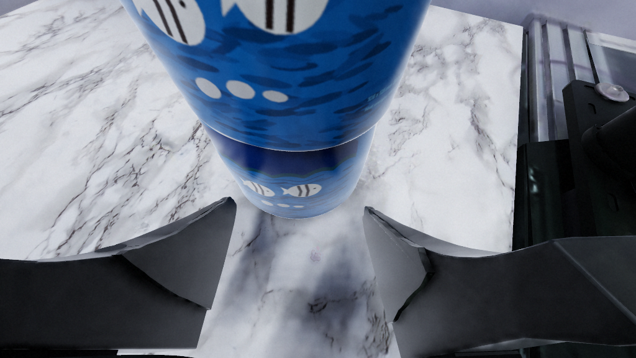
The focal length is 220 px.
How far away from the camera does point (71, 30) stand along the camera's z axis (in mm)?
309

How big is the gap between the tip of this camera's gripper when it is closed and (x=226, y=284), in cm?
8.2

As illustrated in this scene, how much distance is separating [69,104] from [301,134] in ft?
1.036

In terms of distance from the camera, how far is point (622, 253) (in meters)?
0.035

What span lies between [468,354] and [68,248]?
25.8 cm

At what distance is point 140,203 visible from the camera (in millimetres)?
188

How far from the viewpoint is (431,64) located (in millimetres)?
292

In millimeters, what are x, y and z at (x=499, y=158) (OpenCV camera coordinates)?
(182, -21, 220)

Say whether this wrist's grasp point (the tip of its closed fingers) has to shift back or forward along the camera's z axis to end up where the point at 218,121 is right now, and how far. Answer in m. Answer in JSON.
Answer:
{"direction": "back", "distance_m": 0.052}

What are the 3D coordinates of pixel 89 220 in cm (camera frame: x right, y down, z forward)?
(-18.7, 3.4, 17.9)

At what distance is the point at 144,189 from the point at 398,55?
0.223 meters

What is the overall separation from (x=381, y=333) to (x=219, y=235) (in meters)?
0.124

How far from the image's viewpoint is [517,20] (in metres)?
0.377

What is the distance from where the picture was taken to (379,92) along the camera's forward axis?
0.261 feet

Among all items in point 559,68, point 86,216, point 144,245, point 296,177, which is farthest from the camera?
point 559,68

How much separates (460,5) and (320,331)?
0.540 meters

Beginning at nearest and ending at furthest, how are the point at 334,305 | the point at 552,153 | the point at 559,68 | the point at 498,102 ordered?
the point at 334,305, the point at 552,153, the point at 498,102, the point at 559,68

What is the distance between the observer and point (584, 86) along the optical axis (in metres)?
0.235

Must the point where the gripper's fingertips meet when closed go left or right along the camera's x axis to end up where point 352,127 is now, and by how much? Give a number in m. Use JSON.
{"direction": "right", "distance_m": 0.025}

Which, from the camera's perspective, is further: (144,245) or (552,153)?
(552,153)

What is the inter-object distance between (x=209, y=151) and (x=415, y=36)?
0.654ft

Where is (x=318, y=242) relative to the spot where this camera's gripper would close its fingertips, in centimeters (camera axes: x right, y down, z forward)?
(1.2, 3.2, 3.7)

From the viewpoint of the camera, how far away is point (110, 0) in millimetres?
351

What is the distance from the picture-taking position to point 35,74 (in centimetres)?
26.3

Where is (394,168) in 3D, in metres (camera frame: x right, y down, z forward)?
(0.074, -0.010, 0.212)

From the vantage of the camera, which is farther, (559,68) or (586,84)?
(559,68)

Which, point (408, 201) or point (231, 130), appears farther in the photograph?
point (408, 201)
